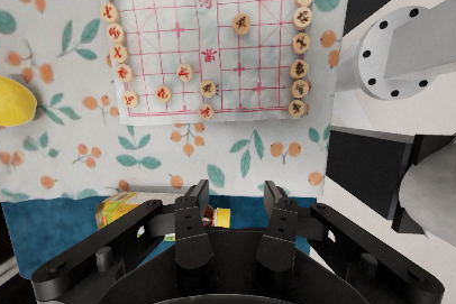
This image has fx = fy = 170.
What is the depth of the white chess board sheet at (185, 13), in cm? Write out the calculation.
True size ≈ 25.1 cm
Edges: (121, 16), (297, 9)
Size in the image = √((297 - 121)² + (16 - 9)²) = 176 px
Depth = focal length · true size / size in the image = 170 · 25.1 / 176 = 24.2 cm
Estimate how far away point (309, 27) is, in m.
0.244
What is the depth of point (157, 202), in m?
0.107
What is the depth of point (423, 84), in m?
0.463
